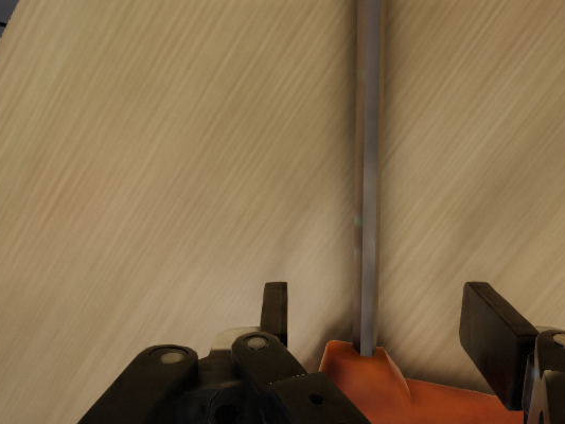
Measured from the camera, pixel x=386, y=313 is 18.7 cm away.
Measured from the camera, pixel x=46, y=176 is 17.3 cm away.
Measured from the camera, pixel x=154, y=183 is 17.4 cm away.
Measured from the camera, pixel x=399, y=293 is 18.5 cm away.
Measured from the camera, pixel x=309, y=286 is 18.4 cm away.
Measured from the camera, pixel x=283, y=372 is 10.4 cm away.
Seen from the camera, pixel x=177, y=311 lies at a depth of 18.6 cm.
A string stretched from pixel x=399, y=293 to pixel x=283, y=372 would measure 9.2 cm.
